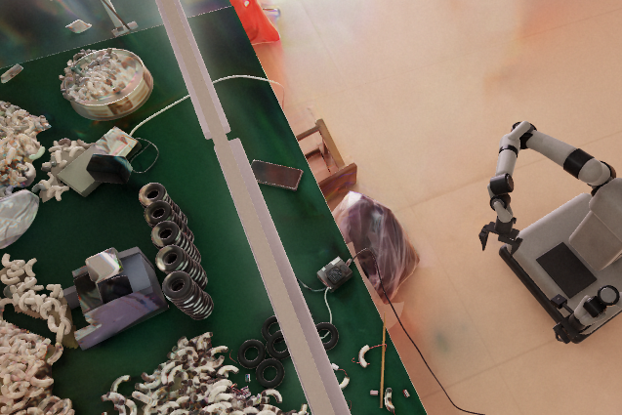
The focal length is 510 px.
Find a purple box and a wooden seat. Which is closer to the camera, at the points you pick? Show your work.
Purple box: pixel (125, 284), depth: about 129.9 cm
Wooden seat: pixel (334, 186), depth: about 236.8 cm
Depths: 129.9 < 236.8
Closer to the camera: purple box
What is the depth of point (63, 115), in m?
1.742
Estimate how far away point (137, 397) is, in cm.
122.8
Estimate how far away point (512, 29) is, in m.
3.070
